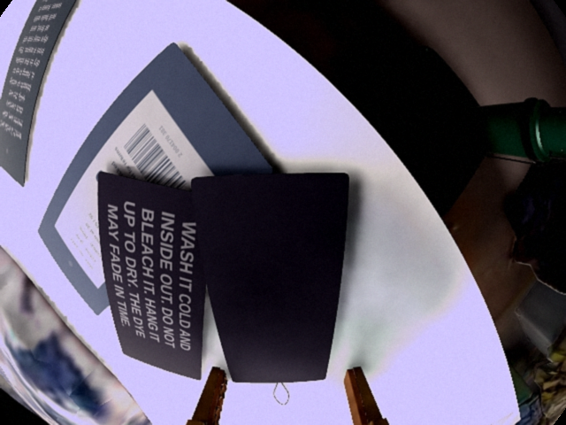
Input: which one is more distant the spot at pixel column 198, row 359 or the spot at pixel column 267, row 152
Output: the spot at pixel column 198, row 359
Input: Say how far the spot at pixel column 91, row 320 is from the spot at pixel column 267, row 152. I need it in cm.
Output: 13.6 centimetres
Input: distance camera the spot at pixel column 91, row 320
I need it in cm.
Output: 9.6 centimetres
